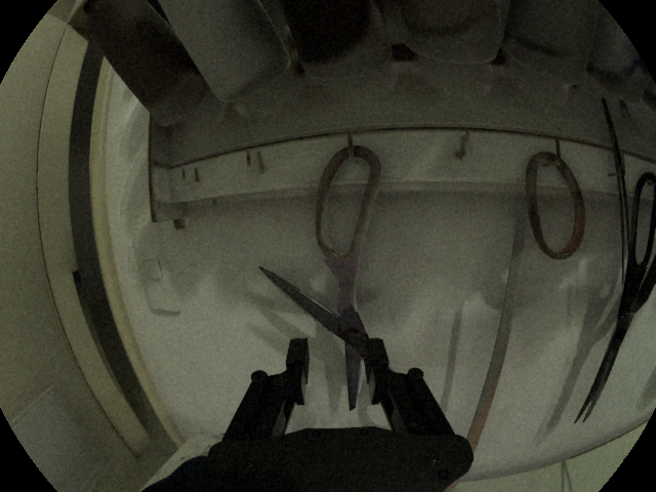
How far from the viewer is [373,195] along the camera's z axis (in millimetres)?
148

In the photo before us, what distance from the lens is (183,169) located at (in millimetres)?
169

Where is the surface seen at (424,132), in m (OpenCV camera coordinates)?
(0.060, -0.070, 0.136)

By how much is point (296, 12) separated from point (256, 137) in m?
0.100

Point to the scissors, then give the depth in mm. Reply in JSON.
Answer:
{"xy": [347, 329], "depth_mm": 172}

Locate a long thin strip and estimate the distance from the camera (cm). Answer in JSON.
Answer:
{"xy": [499, 349], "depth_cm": 14.1}

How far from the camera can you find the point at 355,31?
0.090 meters

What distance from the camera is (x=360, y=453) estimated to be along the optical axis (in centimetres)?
6.2

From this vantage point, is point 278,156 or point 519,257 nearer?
point 519,257

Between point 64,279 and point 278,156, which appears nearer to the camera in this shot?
point 278,156

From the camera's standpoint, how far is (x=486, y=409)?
15.0cm

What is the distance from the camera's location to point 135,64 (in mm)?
95

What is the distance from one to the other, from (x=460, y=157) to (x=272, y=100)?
5.36 inches

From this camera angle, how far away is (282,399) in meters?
0.086

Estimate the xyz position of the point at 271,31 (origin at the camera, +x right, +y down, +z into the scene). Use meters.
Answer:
(-0.033, -0.125, 0.106)

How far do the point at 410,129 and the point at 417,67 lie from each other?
4.8 cm

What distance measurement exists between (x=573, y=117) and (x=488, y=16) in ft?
0.363

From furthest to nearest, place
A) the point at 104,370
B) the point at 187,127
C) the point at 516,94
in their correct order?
the point at 104,370, the point at 187,127, the point at 516,94

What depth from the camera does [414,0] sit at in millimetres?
71
